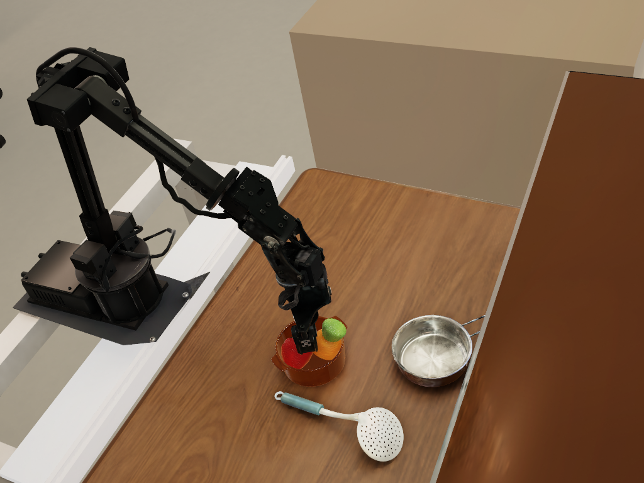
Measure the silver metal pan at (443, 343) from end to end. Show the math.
Physical size: about 9.5 cm
Edges: (391, 350), (471, 350)
Apparent size = 471 - 391 = 80 px
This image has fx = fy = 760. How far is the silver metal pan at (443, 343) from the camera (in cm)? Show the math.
Depth = focal length * physical size / apparent size = 760 * 9.5 / 80 = 90.2 cm
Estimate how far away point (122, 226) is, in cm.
99.1
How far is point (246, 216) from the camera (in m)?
0.801
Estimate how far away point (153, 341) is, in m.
1.007
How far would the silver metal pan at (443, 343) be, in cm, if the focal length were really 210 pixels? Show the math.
Depth = focal length * physical size / apparent size = 210 * 9.5 / 80 = 24.9 cm
